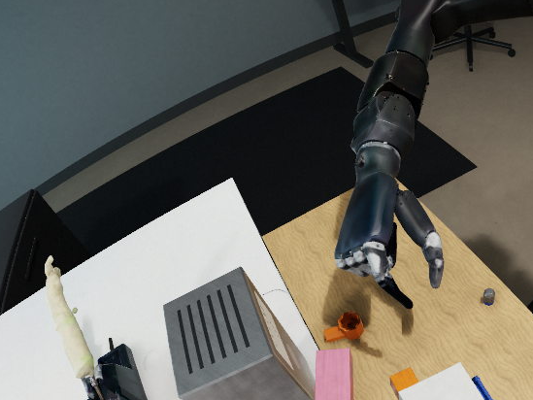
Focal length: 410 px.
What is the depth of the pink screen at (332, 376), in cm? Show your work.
Actual size ~ 1.9 cm
Edge pixels: (315, 376), (353, 376)
Apparent size = 353 - 315 = 38 px
Distance = focal length * actual size / apparent size = 410 * 1.9 / 38 = 20.5 cm
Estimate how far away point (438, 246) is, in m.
0.438
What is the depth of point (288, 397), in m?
0.395
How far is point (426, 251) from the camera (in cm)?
43.6
